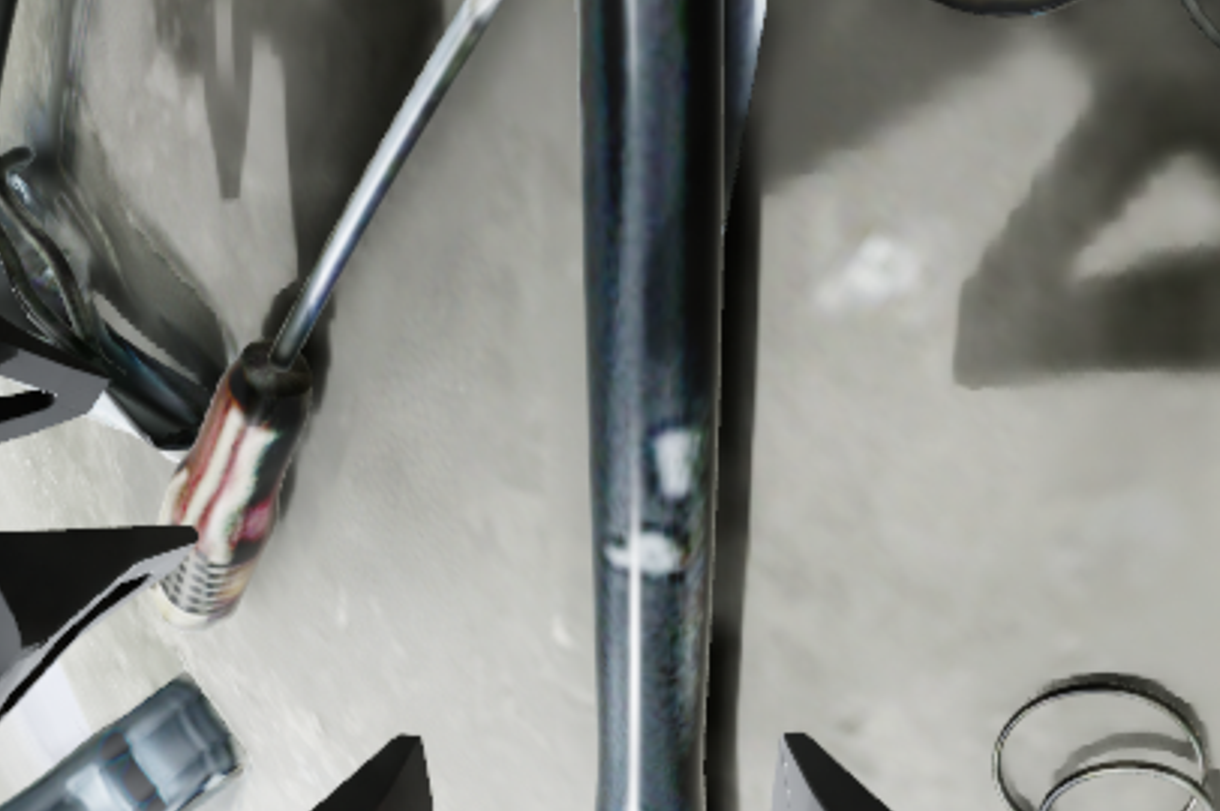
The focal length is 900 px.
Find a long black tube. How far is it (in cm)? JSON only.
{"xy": [638, 172], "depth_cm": 12.2}
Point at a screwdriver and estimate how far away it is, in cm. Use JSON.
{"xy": [223, 497], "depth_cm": 22.6}
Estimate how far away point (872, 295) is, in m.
0.133
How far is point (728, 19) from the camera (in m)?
0.131
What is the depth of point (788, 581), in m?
0.155
